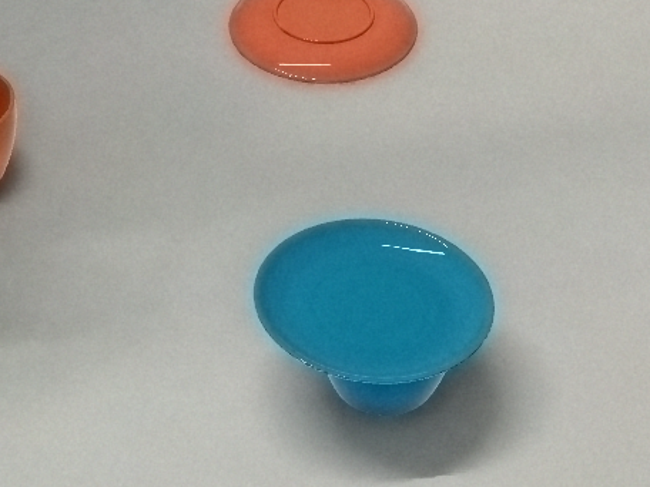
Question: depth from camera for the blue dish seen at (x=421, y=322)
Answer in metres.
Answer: 0.856 m

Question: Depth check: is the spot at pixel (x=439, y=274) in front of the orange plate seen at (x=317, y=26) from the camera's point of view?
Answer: Yes

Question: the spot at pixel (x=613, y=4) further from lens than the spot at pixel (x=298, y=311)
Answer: Yes

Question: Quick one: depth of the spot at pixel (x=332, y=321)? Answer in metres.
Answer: 0.853 m

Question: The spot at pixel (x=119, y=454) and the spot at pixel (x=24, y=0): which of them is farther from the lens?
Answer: The spot at pixel (x=24, y=0)

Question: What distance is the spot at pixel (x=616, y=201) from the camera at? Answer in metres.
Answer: 0.983 m

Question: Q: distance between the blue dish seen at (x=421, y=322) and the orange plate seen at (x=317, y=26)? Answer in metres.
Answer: 0.260 m

